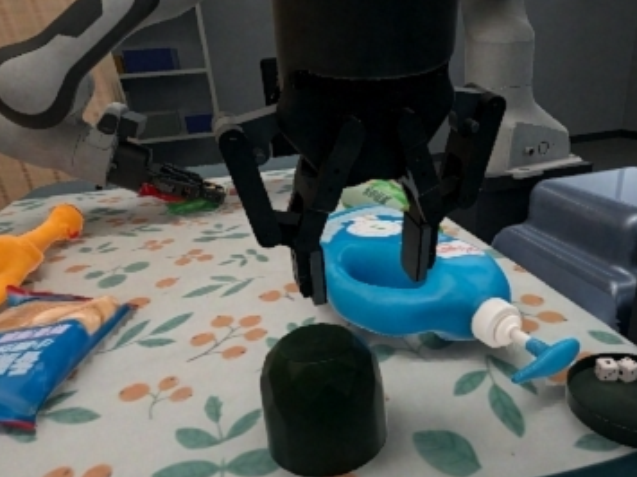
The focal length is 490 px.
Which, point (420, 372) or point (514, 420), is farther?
point (420, 372)

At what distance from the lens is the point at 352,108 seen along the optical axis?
0.700 feet

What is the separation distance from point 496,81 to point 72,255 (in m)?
0.683

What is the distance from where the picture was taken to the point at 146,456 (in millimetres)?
314

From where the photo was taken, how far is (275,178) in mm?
1032

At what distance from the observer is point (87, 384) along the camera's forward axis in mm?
399

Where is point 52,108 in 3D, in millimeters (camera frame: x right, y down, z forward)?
(-333, -162, 672)

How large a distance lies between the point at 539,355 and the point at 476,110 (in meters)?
0.167

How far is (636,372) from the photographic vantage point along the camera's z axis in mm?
309

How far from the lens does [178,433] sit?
33.1cm

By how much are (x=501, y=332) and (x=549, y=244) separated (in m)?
0.396

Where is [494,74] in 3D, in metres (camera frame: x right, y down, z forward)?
(0.283, -0.262, 0.781)

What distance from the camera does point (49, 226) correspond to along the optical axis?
71.4cm

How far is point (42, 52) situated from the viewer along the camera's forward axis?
2.140 ft

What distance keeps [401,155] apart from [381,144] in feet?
0.040

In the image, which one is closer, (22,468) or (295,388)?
(295,388)

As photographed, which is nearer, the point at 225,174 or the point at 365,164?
the point at 365,164

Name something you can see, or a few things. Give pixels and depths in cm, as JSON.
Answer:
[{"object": "blue snack bag", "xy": [8, 368], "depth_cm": 38.3}, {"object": "dark cup", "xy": [341, 427], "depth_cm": 26.5}]
